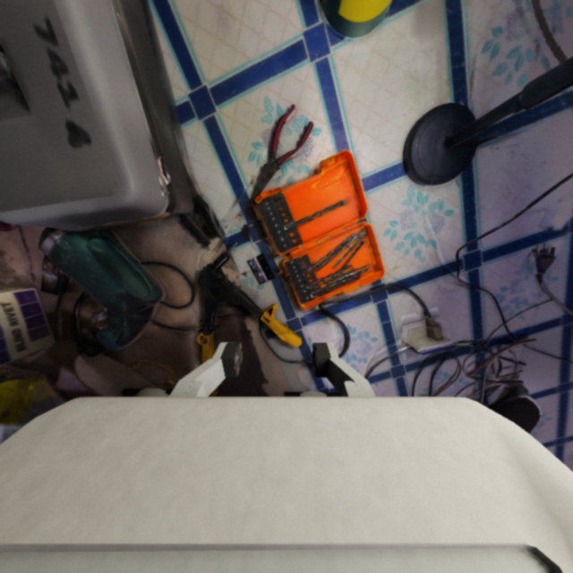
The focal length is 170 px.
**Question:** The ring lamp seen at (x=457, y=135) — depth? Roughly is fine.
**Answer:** approximately 28 cm

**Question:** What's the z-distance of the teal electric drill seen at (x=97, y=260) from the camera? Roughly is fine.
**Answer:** approximately 30 cm

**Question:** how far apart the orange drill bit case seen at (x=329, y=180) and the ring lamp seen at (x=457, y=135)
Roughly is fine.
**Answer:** approximately 21 cm

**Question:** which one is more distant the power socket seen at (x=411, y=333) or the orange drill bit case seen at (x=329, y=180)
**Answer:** the power socket

